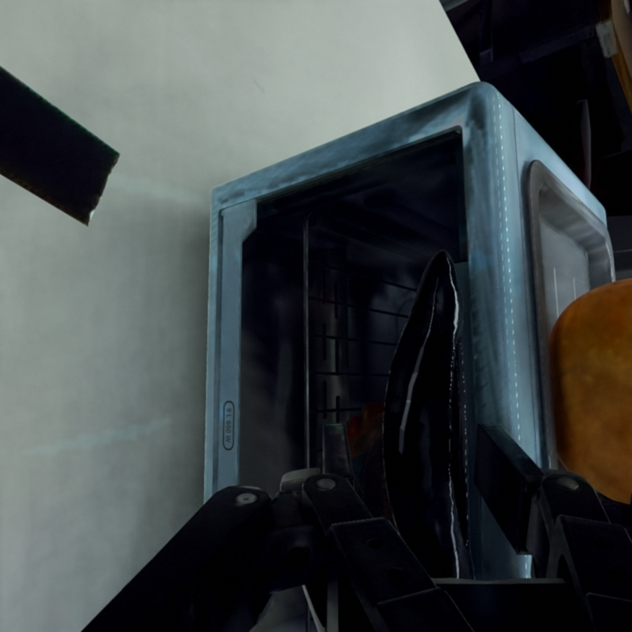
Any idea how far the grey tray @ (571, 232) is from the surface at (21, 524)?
312 mm
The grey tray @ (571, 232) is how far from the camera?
281 mm
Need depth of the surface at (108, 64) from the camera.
298 mm
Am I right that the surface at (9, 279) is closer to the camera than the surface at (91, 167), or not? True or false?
true
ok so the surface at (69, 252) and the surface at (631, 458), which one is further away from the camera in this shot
the surface at (69, 252)
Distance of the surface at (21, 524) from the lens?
240 mm
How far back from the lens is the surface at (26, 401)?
247 mm
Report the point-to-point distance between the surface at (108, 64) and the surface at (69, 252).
115 mm
